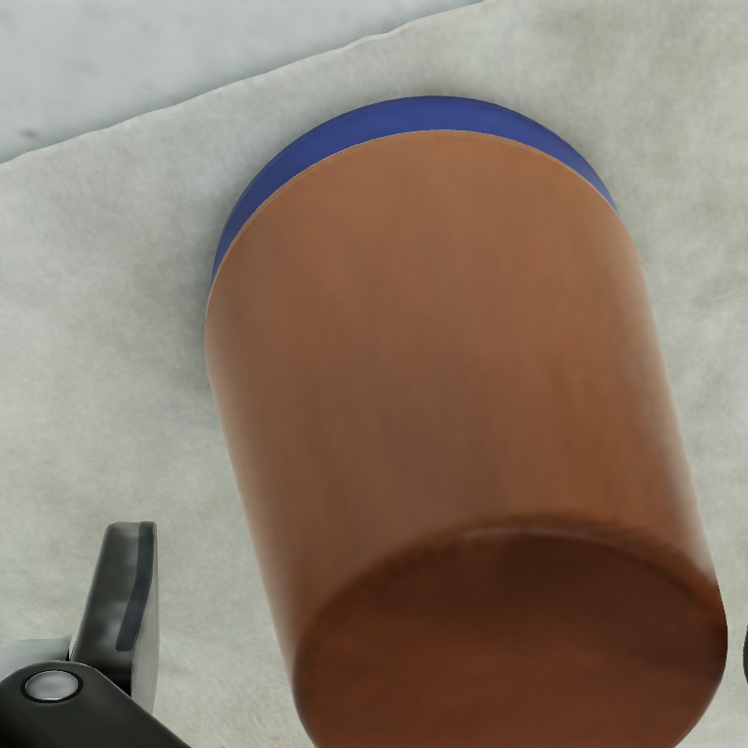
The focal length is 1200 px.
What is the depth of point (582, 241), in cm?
17.9
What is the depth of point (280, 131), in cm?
21.0
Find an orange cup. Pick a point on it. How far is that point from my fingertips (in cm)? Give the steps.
Where the fingertips would meet: at (442, 557), depth ≈ 17.1 cm
Orange cup: at (561, 558), depth ≈ 13.5 cm
Ahead = object depth - fingertip depth = 13.5 - 17.1 = -3.6 cm
Right of the fingertips ≈ 0.8 cm
Down from the fingertips ≈ -0.5 cm
Distance = √(ahead² + right² + down²) = √((-3.6)² + 0.8² + (-0.5)²) = 3.7 cm
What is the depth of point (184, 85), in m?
0.209
